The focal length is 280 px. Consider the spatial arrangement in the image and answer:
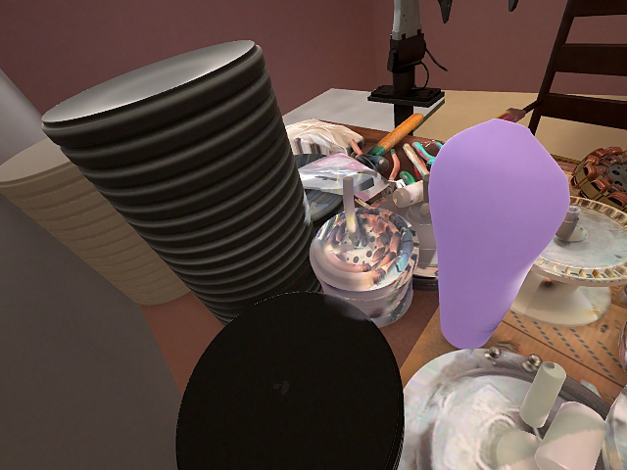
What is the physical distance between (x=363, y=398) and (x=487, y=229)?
0.156 metres

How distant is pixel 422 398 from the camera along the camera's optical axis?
24.8 cm

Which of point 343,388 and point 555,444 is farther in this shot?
point 343,388

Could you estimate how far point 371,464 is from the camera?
188 mm

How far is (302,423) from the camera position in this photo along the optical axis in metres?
0.215

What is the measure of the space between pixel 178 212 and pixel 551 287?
0.396m

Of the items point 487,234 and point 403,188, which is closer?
point 487,234

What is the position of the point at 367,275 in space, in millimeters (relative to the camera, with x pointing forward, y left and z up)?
(281, -55, -41)

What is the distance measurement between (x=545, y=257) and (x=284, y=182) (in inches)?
10.70

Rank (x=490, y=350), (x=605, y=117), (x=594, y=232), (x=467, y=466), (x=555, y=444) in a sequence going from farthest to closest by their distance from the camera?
(x=605, y=117), (x=594, y=232), (x=490, y=350), (x=467, y=466), (x=555, y=444)

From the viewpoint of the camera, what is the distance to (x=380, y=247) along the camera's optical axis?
0.317 meters

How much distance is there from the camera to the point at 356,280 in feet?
0.933

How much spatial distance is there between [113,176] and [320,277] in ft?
0.692

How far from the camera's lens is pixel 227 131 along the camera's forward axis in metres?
0.218

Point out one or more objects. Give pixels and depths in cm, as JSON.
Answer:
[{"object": "round motor component", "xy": [349, 252], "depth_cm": 32.4}, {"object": "hammer", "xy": [418, 118], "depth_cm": 68.6}]

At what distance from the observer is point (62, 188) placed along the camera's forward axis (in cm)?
31.3

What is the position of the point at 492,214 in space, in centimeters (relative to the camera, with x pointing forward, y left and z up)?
(16.4, -10.6, 1.2)

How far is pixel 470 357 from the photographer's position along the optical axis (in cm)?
26.2
